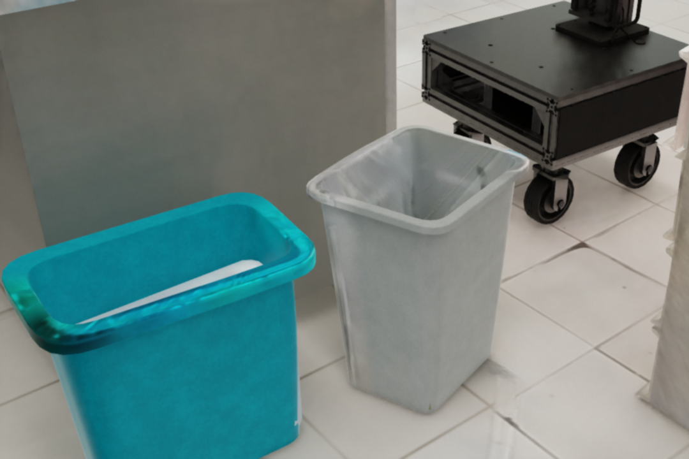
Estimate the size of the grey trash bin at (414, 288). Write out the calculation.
Actual size ≈ 53.1 cm
Edges: (373, 393), (427, 126)
Apparent size = sqrt((427 - 373)^2 + (393 - 126)^2) = 272 px
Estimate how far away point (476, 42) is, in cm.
239.4
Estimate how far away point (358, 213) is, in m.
1.557
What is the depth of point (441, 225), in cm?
150.5
